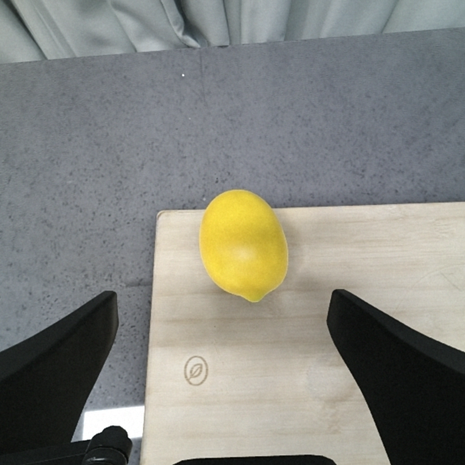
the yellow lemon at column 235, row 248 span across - 6 cm
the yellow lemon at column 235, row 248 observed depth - 16 cm
